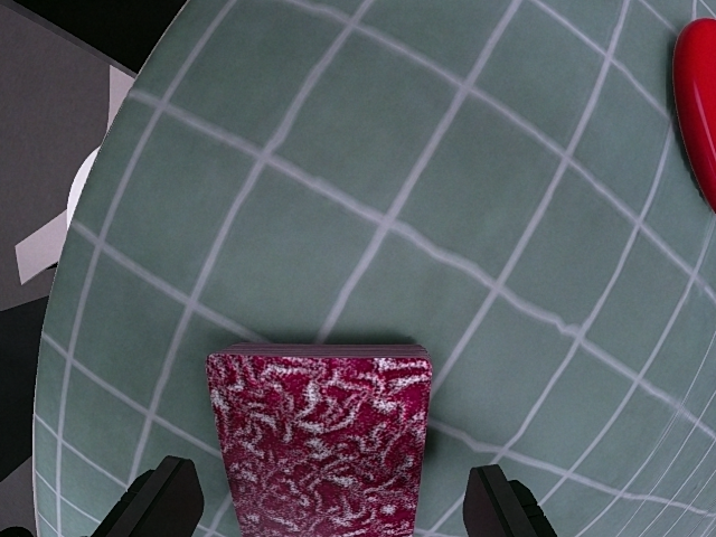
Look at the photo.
Not the pixel distance, the real one: how far is pixel (x=175, y=144) from pixel (x=92, y=484)? 15.0 centimetres
Not the pixel distance, the real one: how far is pixel (x=684, y=134) from pixel (x=616, y=226)? 5.2 centimetres
Not the pixel distance, the real one: how far is pixel (x=518, y=327) from pixel (x=543, y=487)? 7.6 centimetres
Which is at a greater distance from the camera, pixel (x=543, y=487) or pixel (x=169, y=169)? pixel (x=543, y=487)
Quick one: how much further out is pixel (x=92, y=484) than pixel (x=684, y=134)? 2.0 centimetres
What's the depth of pixel (x=616, y=226) in this frame? 9.9 centimetres
Estimate how far from the lens pixel (x=518, y=327) is. 10.3 centimetres
